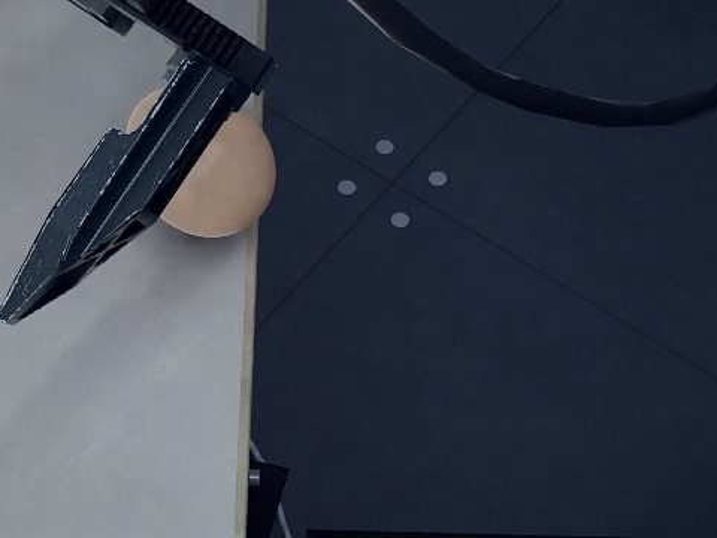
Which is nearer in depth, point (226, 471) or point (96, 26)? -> Point (226, 471).
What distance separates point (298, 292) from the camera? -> About 1.57 m.
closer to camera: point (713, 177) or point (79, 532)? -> Point (79, 532).
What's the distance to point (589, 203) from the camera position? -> About 1.64 m.
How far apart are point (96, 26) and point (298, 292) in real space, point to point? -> About 0.93 m.
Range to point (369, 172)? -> About 1.64 m.
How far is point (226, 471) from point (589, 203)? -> About 1.10 m.
